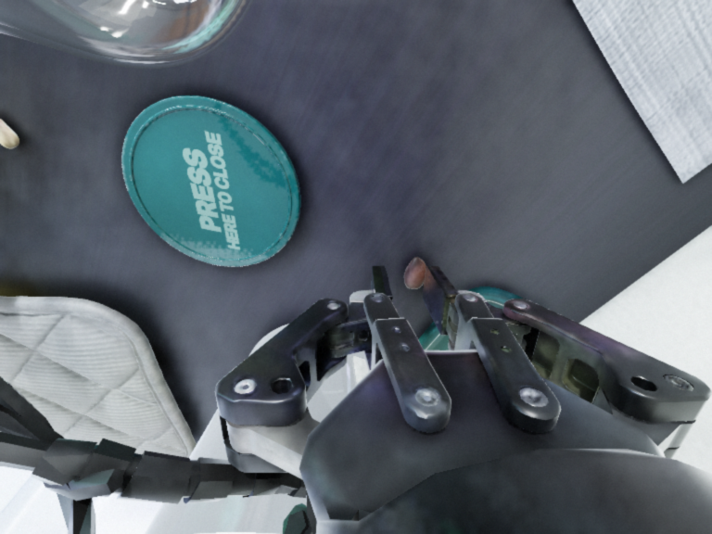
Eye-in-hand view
please estimate depth for pixel 50,444
A: 4.1 in
B: 2.8 in
Answer: B
Of pixel 261,147 and pixel 6,273, which one is farther from the camera?
A: pixel 261,147
B: pixel 6,273
Answer: B
I'm trying to figure out if pixel 161,484 or the green round lid seen at 235,202 is closer to the camera. Which?
A: pixel 161,484
B: the green round lid seen at 235,202
Answer: A
Work out whether pixel 352,240 or pixel 93,430 is the more distant one.
A: pixel 352,240
B: pixel 93,430
Answer: B
